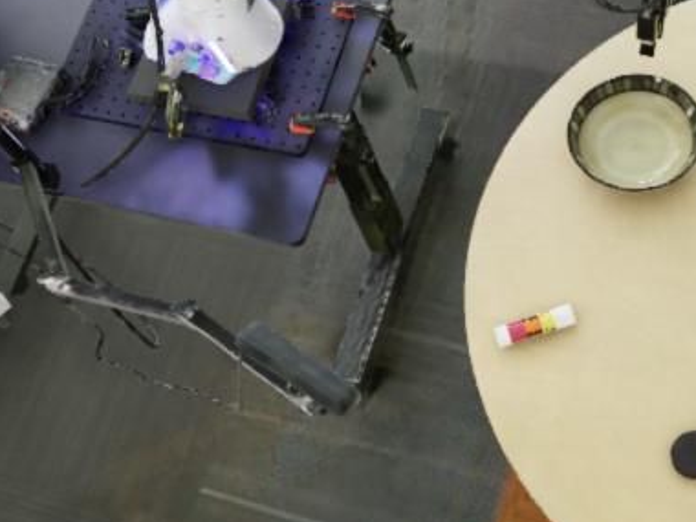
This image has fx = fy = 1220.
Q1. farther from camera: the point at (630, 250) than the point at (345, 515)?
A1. nope

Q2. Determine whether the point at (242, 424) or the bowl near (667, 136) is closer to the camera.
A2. The nearer one is the bowl near (667, 136).

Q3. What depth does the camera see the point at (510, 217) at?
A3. The point at (510, 217) sits about 6.0 feet away.

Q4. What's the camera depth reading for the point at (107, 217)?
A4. Looks like 9.4 feet.

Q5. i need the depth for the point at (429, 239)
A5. 8.7 feet.

